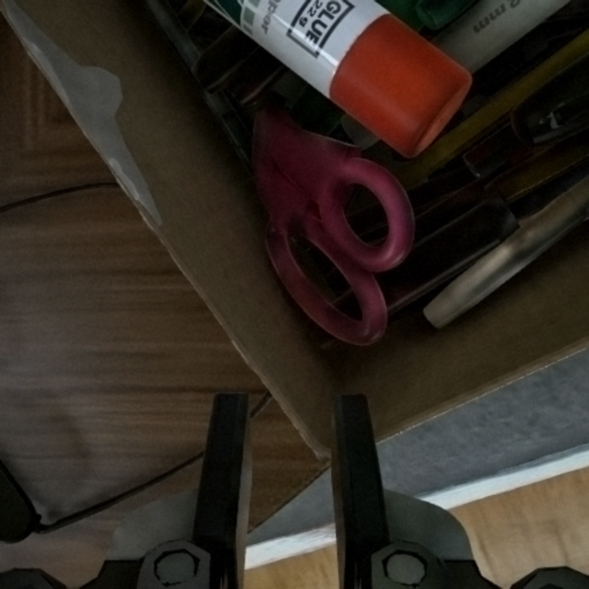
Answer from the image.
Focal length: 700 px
The distance of the sunglasses at x=12, y=527 from the pen at x=530, y=247 is about 9.8 in.
Looking through the camera, the pen at x=530, y=247 is about 7.3 in away.
The surface at x=312, y=563 is at a depth of 55.5 in.
With the sunglasses at x=12, y=527 set to zero depth, the surface at x=507, y=427 sits at 19.0 in.
